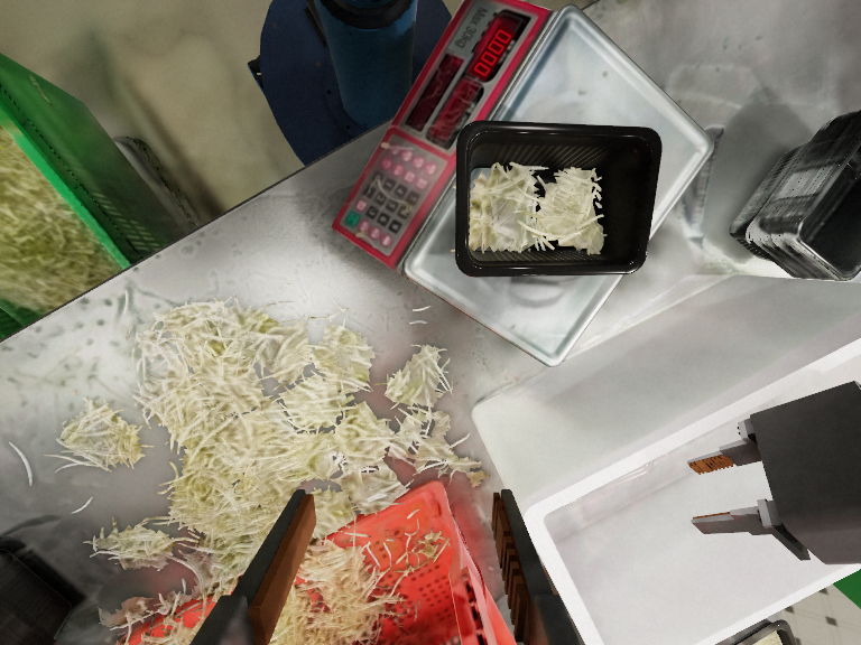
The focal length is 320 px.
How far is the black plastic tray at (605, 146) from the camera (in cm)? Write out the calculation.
Real size ≈ 18.3 cm
Edge pixels: (455, 198), (654, 202)
Size in pixels = √((654 − 455)² + (202 − 198)²) = 199 px
Depth = focal length × real size / size in pixels = 320 × 18.3 / 199 = 29.4 cm
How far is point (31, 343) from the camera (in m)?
0.394
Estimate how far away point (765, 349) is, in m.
0.334
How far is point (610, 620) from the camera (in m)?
0.418
